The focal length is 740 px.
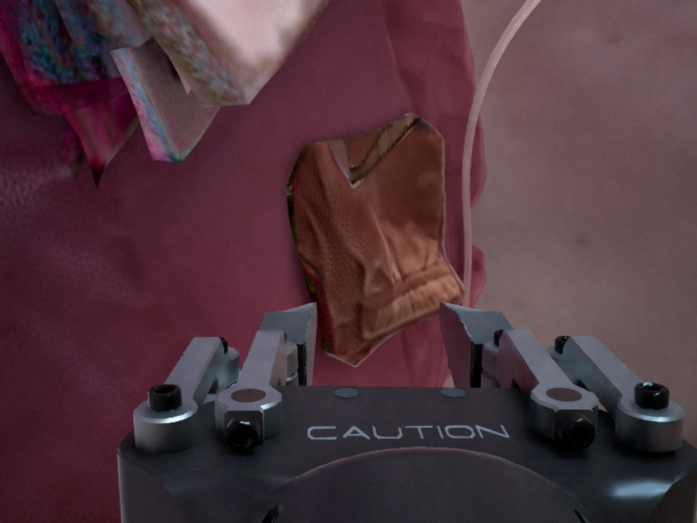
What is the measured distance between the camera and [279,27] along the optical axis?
17.5 cm

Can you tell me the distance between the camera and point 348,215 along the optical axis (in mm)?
399

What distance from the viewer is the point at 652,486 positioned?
10.8 cm

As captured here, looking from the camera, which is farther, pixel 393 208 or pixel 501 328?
pixel 393 208

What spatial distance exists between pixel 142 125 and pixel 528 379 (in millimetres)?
141

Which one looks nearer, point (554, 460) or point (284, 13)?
point (554, 460)

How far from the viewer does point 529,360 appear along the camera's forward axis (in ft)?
0.45

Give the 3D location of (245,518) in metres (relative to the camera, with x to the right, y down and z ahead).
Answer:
(-0.014, 0.034, 0.099)

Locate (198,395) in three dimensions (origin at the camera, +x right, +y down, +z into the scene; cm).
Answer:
(-2.6, 2.3, 12.8)

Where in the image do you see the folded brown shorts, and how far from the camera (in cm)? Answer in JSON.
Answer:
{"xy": [395, 177], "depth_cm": 46.5}

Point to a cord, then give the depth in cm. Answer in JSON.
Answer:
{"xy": [525, 10], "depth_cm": 43.7}

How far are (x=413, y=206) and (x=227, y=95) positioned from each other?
1.096 ft

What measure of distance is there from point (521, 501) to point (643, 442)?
0.04m

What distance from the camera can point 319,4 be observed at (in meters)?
0.19

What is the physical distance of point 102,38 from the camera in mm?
190

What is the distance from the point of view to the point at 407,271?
0.46 m

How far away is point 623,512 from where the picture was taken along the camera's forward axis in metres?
0.10

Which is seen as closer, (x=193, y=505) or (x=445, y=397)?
(x=193, y=505)

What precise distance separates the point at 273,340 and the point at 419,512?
3.02 inches
